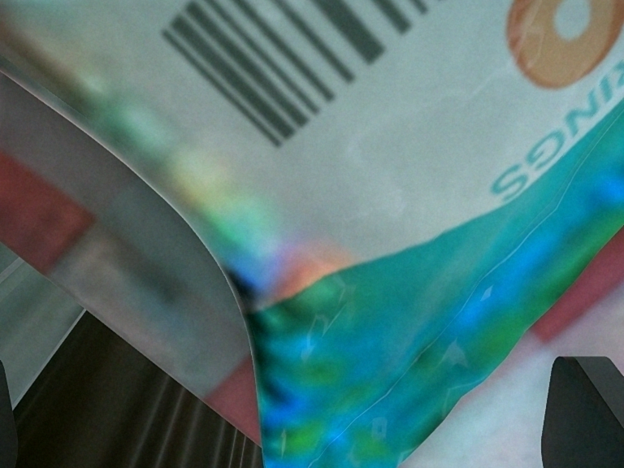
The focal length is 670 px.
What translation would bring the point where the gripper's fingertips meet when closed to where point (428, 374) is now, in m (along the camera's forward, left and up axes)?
(0.004, -0.025, 0.001)

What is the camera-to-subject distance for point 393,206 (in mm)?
88

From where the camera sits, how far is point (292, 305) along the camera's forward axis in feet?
0.320

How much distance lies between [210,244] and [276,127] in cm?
2.3

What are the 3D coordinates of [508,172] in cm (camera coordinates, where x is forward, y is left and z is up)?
(9.2, -2.7, 0.8)

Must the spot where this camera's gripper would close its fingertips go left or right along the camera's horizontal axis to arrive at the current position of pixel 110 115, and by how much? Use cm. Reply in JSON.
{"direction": "left", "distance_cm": 2.0}

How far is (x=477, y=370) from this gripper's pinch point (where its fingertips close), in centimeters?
3.4

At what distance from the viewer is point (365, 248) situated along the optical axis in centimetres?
9.3

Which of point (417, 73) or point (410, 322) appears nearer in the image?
point (417, 73)

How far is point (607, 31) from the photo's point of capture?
0.084 m

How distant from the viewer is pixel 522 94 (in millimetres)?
82

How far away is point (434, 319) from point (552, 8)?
0.172ft

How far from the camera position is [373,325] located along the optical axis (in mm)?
103

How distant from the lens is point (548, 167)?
0.320 feet

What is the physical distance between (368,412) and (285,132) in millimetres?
60

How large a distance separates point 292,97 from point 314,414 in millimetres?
59

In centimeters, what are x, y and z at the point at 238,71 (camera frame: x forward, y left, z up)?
(7.7, 0.8, 1.8)

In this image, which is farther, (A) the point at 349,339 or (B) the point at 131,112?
(A) the point at 349,339

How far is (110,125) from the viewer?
0.277ft

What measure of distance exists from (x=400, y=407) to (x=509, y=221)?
0.130ft

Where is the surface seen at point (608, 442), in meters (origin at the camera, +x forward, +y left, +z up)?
(0.084, -0.037, -0.026)

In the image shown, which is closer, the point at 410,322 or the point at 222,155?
the point at 222,155

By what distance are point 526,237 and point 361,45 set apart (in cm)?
5.0

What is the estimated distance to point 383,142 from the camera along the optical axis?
3.25 inches
